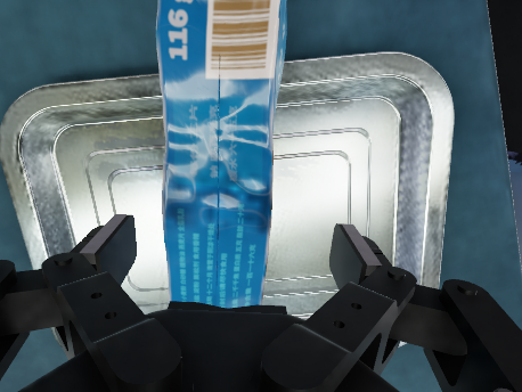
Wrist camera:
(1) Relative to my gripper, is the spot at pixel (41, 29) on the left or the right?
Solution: Left.
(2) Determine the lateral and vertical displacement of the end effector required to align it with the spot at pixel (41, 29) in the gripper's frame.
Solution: Left: 108 millimeters, up: 89 millimeters.
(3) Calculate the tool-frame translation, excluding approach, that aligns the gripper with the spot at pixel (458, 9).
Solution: Right: 119 millimeters, up: 98 millimeters.
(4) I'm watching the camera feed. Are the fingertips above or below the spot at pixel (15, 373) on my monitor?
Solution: Above.
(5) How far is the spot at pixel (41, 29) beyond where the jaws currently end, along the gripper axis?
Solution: About 74 millimeters.
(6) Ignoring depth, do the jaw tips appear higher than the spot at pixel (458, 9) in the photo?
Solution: No.
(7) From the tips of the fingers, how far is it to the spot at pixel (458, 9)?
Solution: About 172 millimeters.
